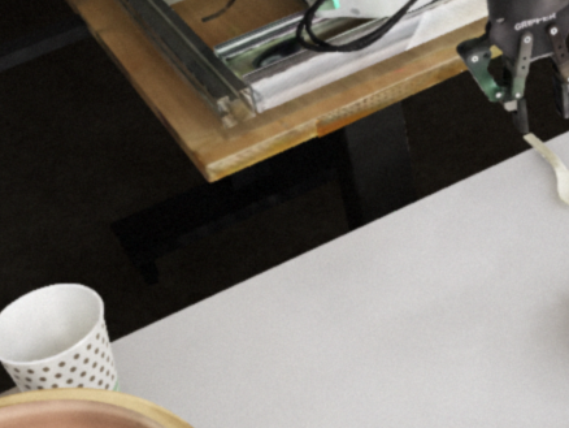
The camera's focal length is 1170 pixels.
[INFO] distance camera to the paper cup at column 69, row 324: 0.950 meters
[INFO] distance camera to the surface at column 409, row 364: 0.945 meters
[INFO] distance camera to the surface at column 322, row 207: 2.543 meters
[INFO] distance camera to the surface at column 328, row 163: 2.451 meters
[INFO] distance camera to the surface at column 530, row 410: 0.880 meters
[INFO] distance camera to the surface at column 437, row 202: 1.107 meters
